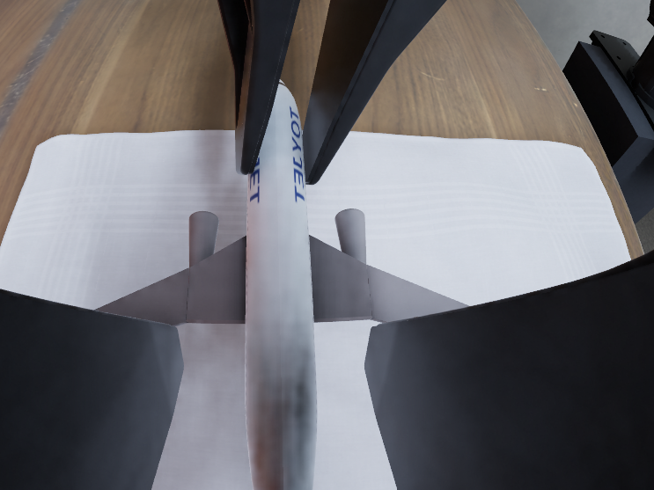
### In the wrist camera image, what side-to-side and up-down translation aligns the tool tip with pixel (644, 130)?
Right by 34.6 cm, up by 1.4 cm.

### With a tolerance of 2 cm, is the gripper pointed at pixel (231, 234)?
No.

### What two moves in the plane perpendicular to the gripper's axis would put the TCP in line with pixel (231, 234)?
Left by 2.2 cm, down by 4.1 cm.

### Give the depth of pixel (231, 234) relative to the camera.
Around 21.5 cm.

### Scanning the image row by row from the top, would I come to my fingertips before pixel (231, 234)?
No.

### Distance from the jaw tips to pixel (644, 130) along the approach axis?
Around 21.7 cm.

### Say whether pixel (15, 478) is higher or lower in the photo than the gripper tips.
Lower.

